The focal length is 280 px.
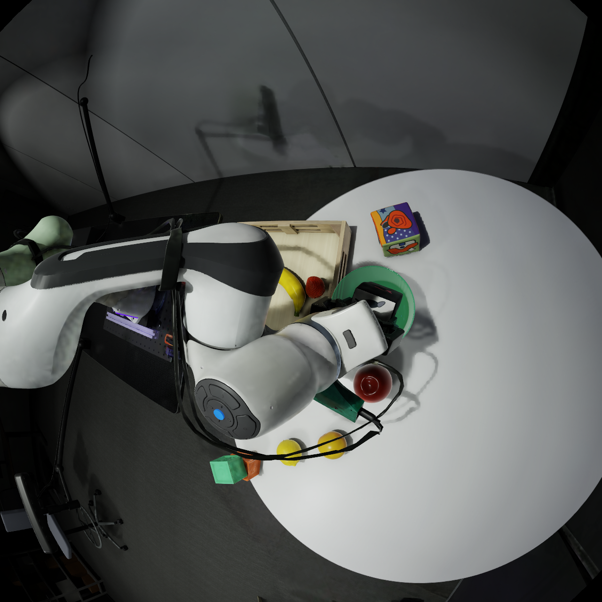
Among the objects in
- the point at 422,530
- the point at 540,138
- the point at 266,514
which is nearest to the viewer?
the point at 422,530

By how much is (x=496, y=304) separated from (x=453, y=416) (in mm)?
238

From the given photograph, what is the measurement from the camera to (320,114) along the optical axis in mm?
1065

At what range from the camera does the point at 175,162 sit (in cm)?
162.3

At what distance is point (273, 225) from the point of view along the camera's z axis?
634mm

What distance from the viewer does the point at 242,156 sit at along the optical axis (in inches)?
59.31

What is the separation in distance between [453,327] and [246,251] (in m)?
0.439

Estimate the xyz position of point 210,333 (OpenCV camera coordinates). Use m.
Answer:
(-0.089, 0.032, 0.263)

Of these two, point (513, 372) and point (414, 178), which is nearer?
point (513, 372)

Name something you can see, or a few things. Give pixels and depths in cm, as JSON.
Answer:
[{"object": "colourful toy cube", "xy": [399, 220], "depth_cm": 48.9}, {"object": "yellow banana", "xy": [296, 290], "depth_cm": 59.0}, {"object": "green block", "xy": [232, 470], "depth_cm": 51.1}]

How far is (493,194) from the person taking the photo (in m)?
0.489

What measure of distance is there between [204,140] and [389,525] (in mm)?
1852

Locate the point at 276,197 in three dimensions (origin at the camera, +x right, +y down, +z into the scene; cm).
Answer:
(-14.7, -62.6, 160.5)

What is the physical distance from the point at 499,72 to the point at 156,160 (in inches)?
79.37

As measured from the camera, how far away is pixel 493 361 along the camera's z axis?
1.457 ft

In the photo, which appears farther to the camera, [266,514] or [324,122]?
[266,514]

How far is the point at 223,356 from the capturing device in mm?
257

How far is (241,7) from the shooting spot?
1.723 ft
